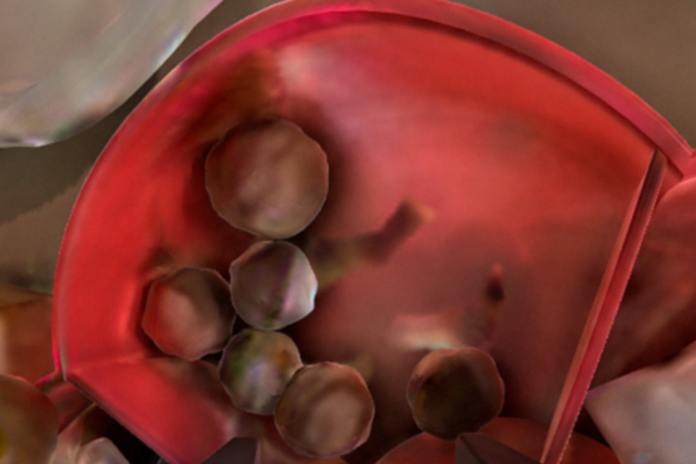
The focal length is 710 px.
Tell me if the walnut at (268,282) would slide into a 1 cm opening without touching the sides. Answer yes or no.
no
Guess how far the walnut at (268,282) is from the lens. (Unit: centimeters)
Around 17.2 cm.
